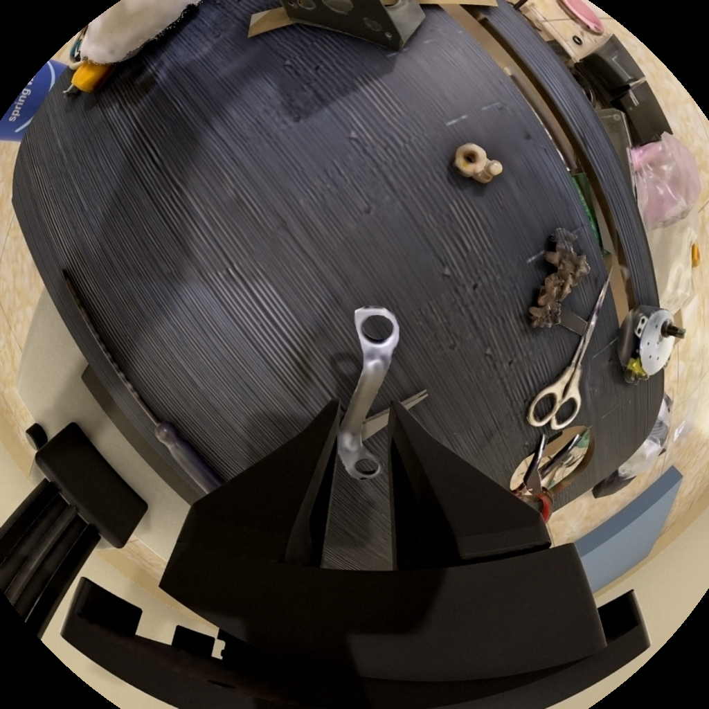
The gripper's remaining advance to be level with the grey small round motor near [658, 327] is 2.5 cm.
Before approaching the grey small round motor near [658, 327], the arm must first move 19.0 cm to the right and 3.5 cm up.
